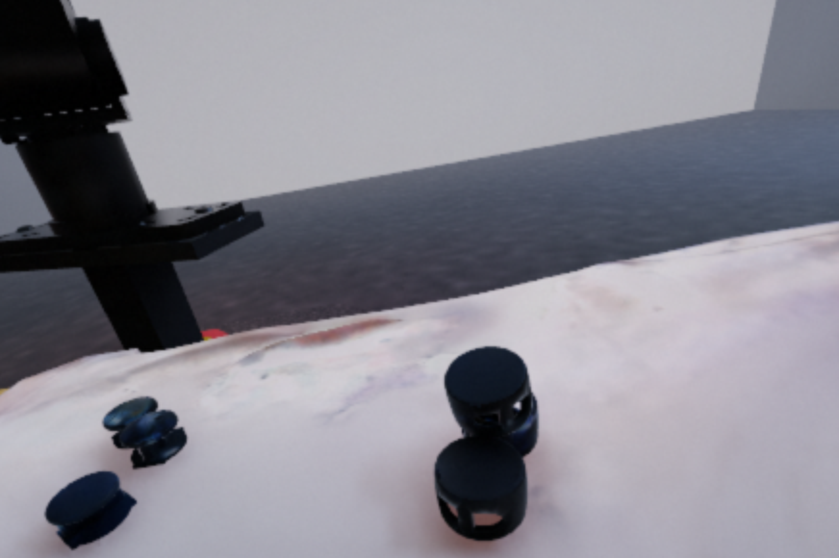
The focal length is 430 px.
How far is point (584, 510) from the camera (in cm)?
7.7
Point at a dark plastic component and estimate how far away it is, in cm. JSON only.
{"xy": [99, 499], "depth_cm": 8.6}
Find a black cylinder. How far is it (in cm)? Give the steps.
Location: (472, 376)
Endpoints: (488, 346), (488, 436)
Span in the image = 436 − 346 = 90 px
Real span ≈ 1.8 cm
Distance from the camera = focal length × real span / span in the image = 430 × 1.8 / 90 = 8.6 cm
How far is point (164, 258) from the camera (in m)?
0.28
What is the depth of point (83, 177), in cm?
28.5
